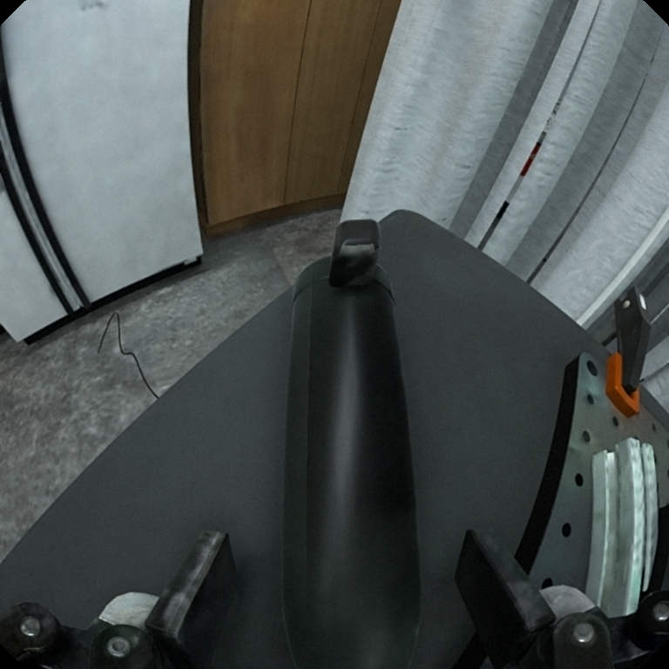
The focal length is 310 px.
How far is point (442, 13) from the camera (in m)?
0.287
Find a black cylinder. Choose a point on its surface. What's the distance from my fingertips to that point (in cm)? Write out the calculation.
Where the fingertips would meet: at (346, 554), depth ≈ 7.4 cm
Black cylinder: at (333, 497), depth ≈ 6.7 cm
Ahead = object depth - fingertip depth = 6.7 - 7.4 = -0.7 cm
Right of the fingertips ≈ -0.4 cm
Down from the fingertips ≈ -2.4 cm
Total distance = √(ahead² + right² + down²) = √((-0.7)² + (-0.4)² + (-2.4)²) = 2.5 cm
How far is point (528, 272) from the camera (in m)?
0.546
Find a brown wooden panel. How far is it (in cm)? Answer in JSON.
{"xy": [238, 119], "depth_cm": 89.0}
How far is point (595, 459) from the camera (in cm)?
10.4
